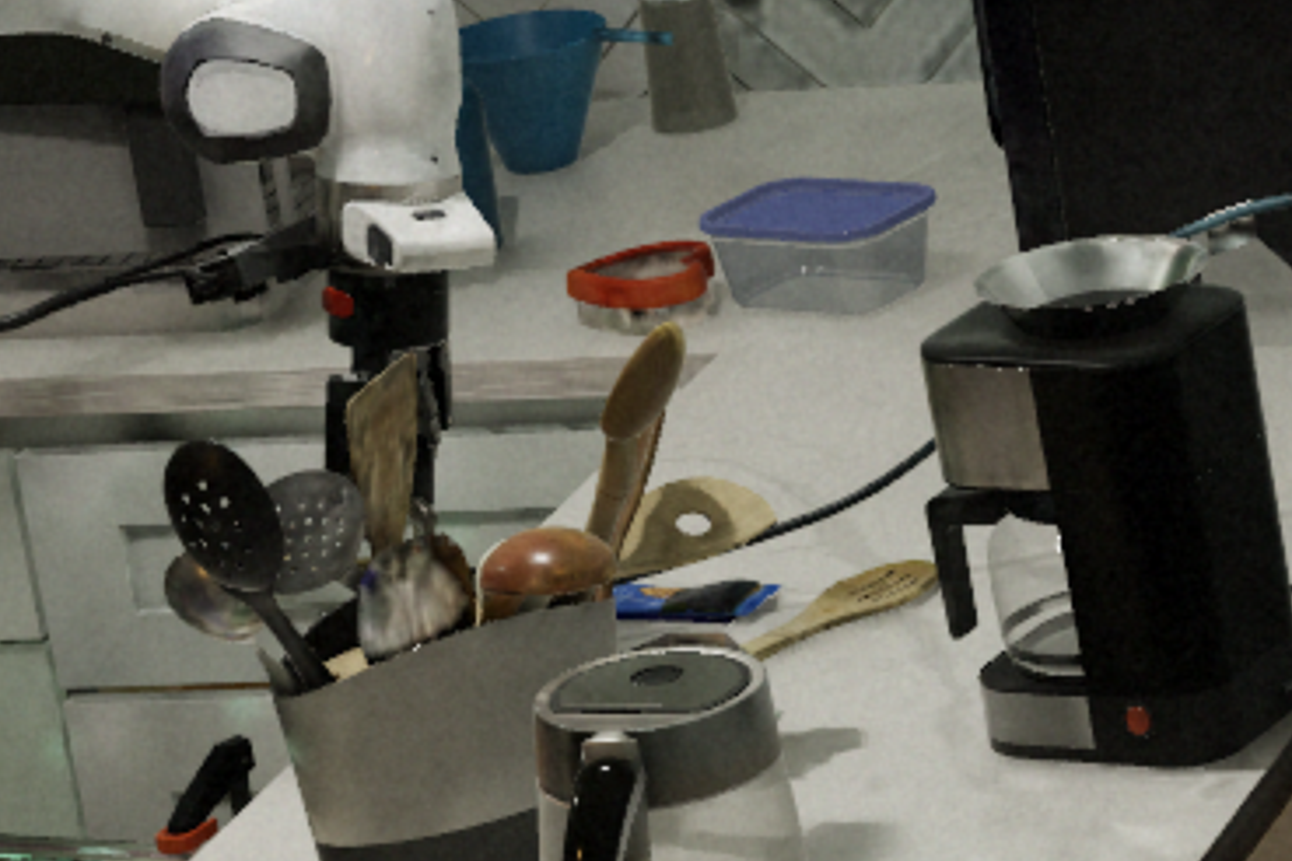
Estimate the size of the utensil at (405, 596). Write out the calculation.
Physical span: about 6.9 cm
Edge pixels: (357, 616), (468, 572)
Apparent span = sqrt((468 - 357)^2 + (616 - 572)^2) = 119 px
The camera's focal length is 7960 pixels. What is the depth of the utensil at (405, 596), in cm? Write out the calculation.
Depth = focal length * physical span / apparent span = 7960 * 6.9 / 119 = 461.5 cm
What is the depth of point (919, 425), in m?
5.296
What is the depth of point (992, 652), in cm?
483.6
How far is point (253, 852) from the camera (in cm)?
469.5
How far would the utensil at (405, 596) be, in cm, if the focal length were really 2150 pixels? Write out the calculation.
Depth = focal length * physical span / apparent span = 2150 * 6.9 / 119 = 124.7 cm
